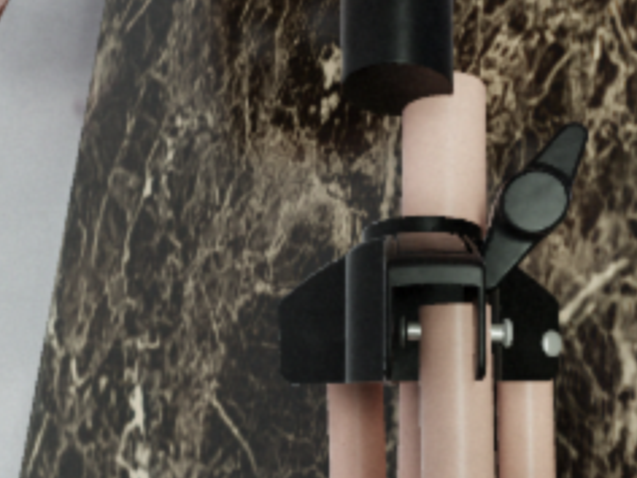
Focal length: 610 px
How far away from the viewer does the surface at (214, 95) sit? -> ~26.8 centimetres
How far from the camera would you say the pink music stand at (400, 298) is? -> ~11.3 centimetres
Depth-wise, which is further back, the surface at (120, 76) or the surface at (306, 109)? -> the surface at (120, 76)
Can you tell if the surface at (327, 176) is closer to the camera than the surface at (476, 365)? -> no
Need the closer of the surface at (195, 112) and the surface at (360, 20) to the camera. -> the surface at (360, 20)
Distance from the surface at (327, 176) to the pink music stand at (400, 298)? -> ~10.7 centimetres
